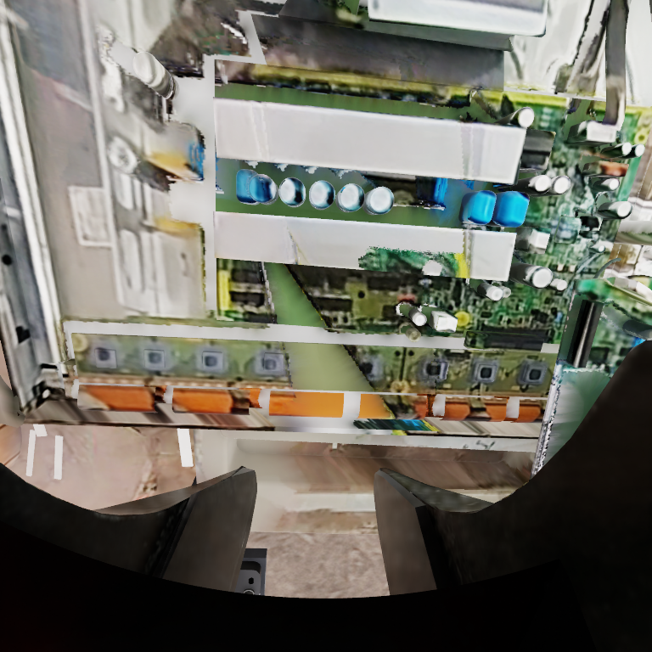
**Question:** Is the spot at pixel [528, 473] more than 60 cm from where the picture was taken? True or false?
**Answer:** false

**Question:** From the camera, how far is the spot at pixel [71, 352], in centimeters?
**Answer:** It's roughly 27.2 cm from the lens.

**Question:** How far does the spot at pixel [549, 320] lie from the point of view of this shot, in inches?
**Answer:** I'd say 10.5 in.

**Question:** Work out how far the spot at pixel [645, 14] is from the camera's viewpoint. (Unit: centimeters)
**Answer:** Estimated at 21.9 cm.

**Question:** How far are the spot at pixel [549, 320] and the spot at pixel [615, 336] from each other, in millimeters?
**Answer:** My estimate is 64 mm.

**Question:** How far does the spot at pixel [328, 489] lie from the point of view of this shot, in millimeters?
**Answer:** Looks like 360 mm.

